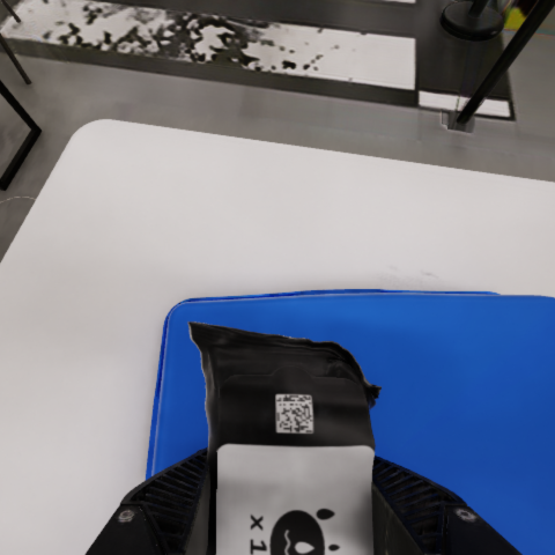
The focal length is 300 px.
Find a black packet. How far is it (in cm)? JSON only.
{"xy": [311, 495], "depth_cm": 10.2}
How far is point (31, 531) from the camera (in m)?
0.222
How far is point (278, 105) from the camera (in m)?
1.429
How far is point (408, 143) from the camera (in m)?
1.335
